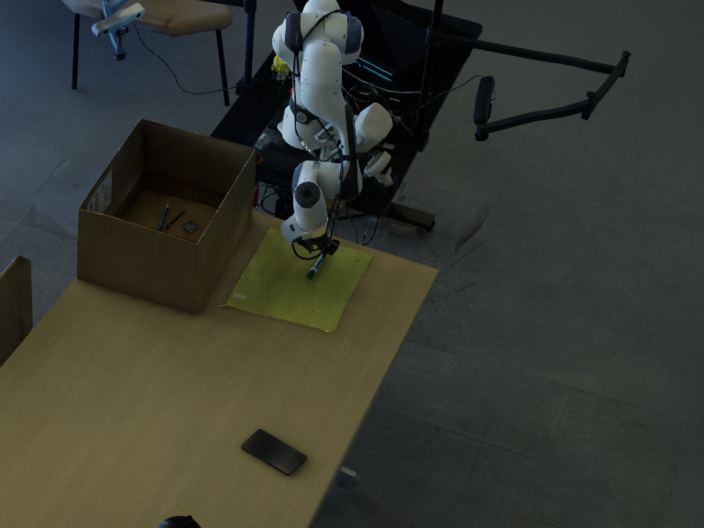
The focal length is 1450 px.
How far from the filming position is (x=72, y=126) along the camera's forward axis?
576.5 centimetres

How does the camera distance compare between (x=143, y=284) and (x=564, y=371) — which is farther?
(x=564, y=371)

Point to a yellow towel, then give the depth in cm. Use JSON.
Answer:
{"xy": [270, 276], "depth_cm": 411.3}

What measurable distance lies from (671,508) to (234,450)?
1641mm

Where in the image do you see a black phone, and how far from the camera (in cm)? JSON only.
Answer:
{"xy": [295, 459], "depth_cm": 360.3}

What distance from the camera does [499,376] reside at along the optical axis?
4.944 m

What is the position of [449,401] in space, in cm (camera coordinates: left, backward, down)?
(-32.4, -483.1, 45.8)

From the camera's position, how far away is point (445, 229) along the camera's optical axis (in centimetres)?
550.8

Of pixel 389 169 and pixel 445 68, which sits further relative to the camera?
pixel 445 68

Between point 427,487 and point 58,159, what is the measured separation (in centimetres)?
204.5

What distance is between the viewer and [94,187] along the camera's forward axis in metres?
3.926

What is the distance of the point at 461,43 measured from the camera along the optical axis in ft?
14.192

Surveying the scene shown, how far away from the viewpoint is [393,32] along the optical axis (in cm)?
484.1

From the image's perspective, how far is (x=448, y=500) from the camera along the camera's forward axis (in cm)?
451.1

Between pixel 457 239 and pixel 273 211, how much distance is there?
702mm

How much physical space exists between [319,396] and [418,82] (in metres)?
1.385

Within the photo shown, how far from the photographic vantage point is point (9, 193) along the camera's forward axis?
5418 mm

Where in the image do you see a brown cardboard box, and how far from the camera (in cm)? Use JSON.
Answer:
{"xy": [147, 171], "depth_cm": 429.5}

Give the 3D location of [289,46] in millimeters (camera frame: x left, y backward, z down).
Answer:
(167, -3880, -581)

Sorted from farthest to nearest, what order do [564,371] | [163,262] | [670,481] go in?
[564,371] > [670,481] > [163,262]
